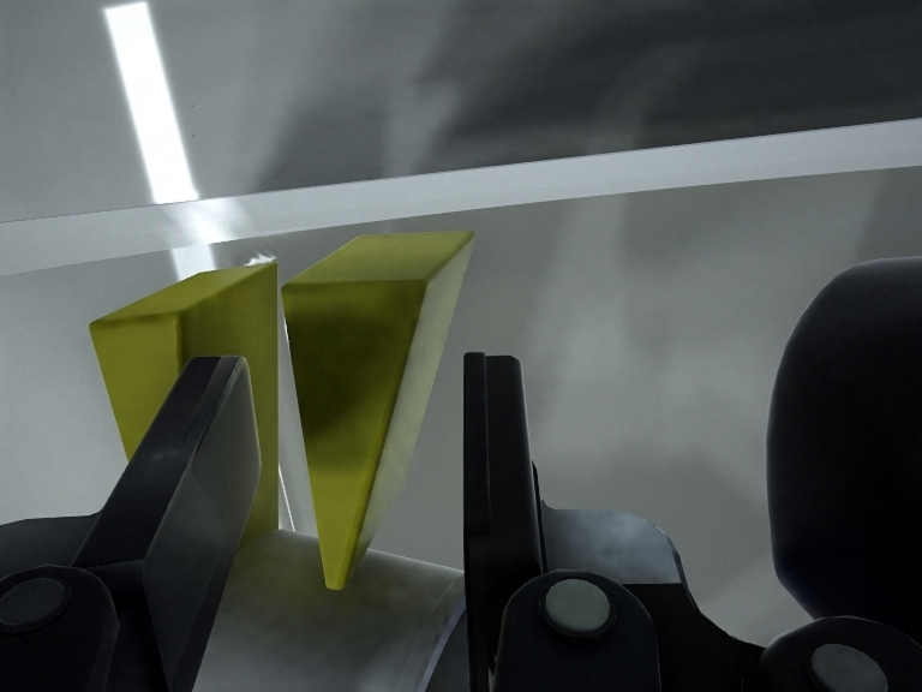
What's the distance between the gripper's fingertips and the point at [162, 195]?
6 cm
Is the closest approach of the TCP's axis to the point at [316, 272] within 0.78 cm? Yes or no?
No
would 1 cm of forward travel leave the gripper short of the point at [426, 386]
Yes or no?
Yes
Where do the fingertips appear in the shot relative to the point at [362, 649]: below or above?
Above
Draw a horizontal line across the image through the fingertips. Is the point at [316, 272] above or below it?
Above
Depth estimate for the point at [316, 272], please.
11 cm
